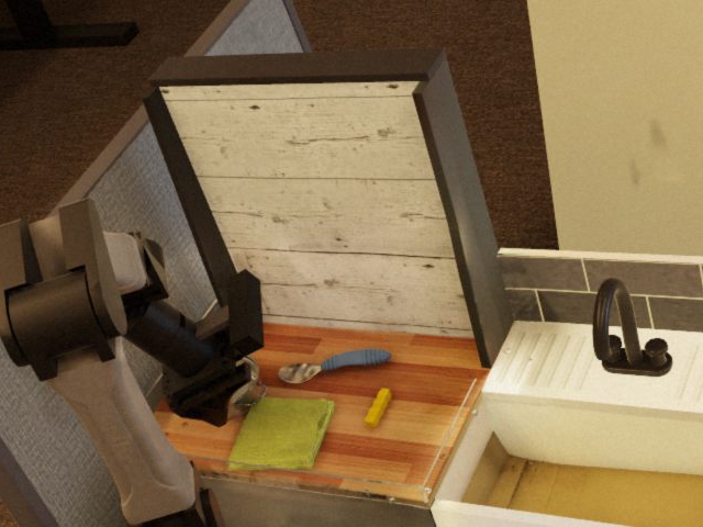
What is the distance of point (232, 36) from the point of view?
1858 mm

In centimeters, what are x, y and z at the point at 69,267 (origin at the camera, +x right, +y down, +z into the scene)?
(-22.8, 0.3, 111.8)

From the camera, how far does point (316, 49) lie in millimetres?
3438

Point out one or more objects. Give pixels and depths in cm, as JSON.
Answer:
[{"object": "yellow wavy stick", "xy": [379, 401], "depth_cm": 152.9}, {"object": "spoon", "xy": [355, 357], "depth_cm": 159.3}]

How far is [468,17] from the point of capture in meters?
3.350

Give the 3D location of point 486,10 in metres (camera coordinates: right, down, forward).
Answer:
(0.325, -0.612, 3.352)

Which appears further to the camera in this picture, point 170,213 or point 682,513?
point 170,213

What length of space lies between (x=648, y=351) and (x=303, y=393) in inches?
15.66

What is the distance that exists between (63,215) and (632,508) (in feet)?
2.237

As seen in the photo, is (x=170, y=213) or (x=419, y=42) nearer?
(x=170, y=213)

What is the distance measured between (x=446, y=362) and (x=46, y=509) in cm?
47.3

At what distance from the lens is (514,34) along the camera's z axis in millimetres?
3218

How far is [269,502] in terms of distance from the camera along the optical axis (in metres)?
1.558

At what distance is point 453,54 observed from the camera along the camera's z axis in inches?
126.99

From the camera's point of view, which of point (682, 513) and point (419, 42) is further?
point (419, 42)

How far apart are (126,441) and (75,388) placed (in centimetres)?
7.6

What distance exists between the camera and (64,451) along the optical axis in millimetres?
1553

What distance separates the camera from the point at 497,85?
120.47 inches
